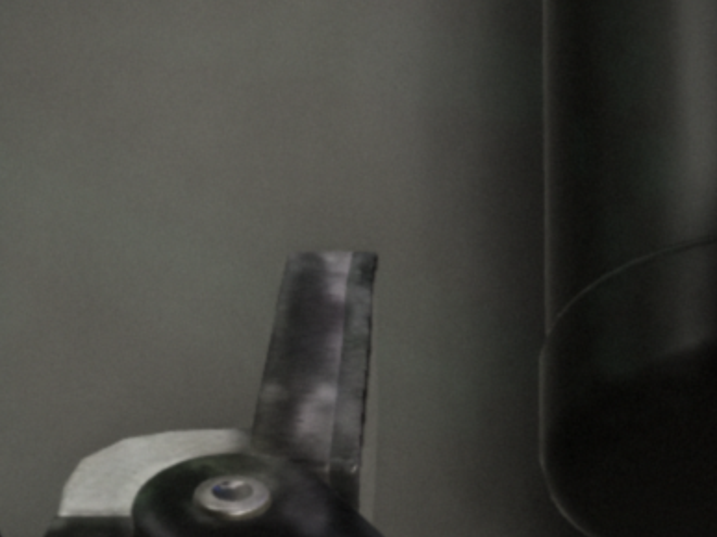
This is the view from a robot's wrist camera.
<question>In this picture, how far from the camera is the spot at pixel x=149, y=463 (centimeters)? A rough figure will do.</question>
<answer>Its depth is about 13 centimeters.</answer>
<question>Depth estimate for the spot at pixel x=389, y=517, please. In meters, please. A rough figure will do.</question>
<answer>Maybe 0.20 meters.</answer>
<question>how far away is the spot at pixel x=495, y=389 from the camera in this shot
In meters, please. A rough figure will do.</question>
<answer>The camera is 0.21 meters from the spot at pixel x=495, y=389.</answer>
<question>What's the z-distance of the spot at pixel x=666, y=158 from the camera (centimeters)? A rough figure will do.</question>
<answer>The spot at pixel x=666, y=158 sits about 17 centimeters away.</answer>
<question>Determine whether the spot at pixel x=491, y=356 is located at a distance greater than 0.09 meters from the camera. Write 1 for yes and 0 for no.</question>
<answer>1</answer>
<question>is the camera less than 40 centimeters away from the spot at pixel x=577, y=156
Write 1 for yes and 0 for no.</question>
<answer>1</answer>
